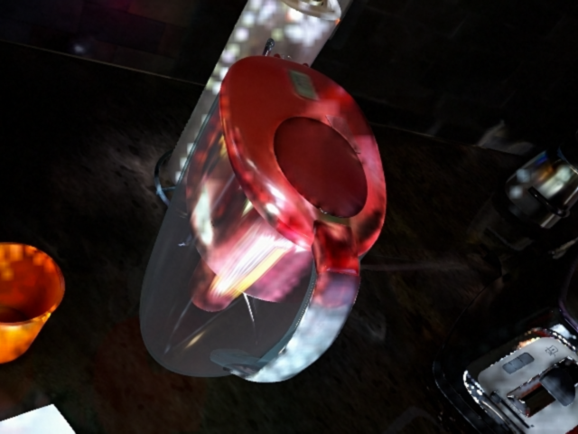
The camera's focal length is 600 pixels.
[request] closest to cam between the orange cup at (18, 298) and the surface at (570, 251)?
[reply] orange cup at (18, 298)
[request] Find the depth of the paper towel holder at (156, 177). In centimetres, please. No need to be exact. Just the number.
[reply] 71
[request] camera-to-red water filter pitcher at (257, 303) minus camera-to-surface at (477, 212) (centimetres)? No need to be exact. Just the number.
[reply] -55
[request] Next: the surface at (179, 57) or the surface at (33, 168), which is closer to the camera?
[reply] surface at (33, 168)
